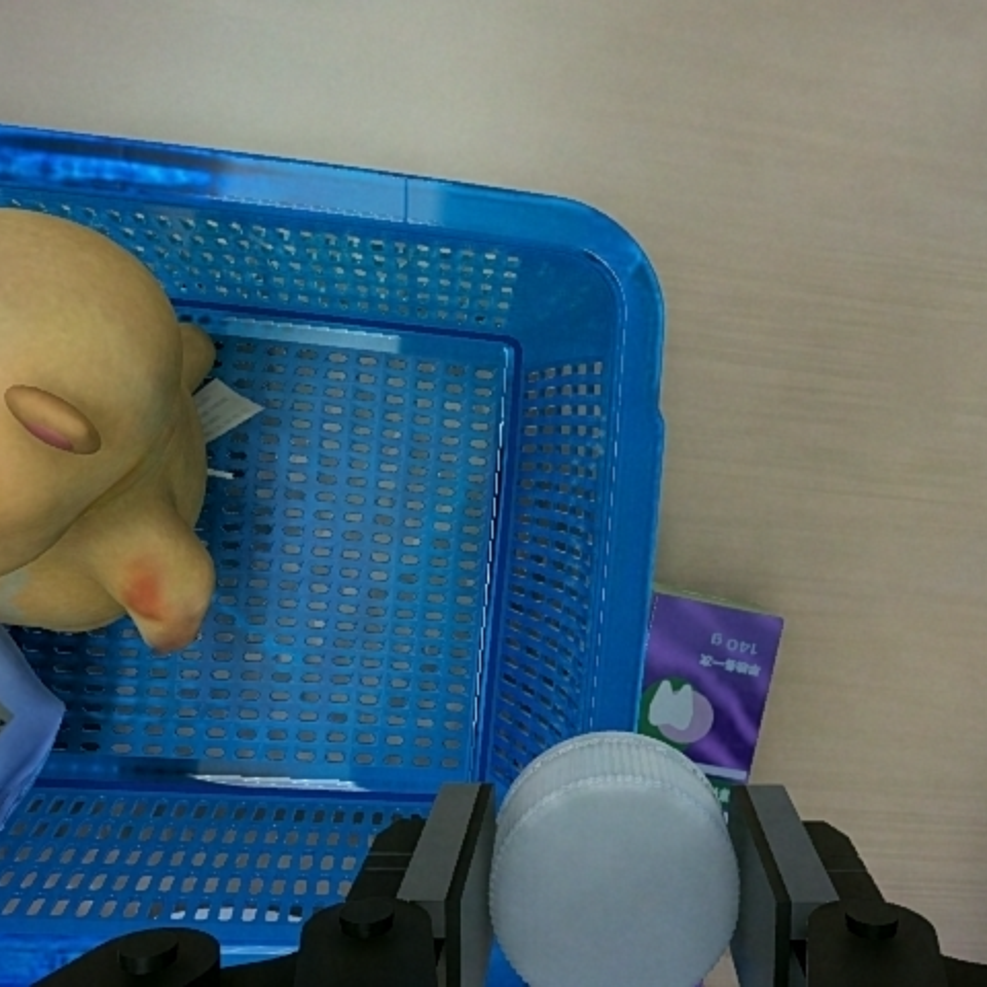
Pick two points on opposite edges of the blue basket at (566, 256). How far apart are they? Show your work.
Actual span ≈ 26.3 cm
Edges: (314, 162), (314, 906)
Span in pixels = 906 - 162 = 744 px
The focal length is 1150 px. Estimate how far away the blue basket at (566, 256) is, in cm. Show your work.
Distance from the camera = focal length · actual span / span in pixels = 1150 · 26.3 / 744 = 40.7 cm
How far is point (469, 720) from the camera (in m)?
0.490
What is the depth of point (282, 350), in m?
0.473
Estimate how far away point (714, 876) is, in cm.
14.1
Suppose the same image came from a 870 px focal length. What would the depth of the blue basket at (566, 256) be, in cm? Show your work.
Distance from the camera = focal length · actual span / span in pixels = 870 · 26.3 / 744 = 30.8 cm
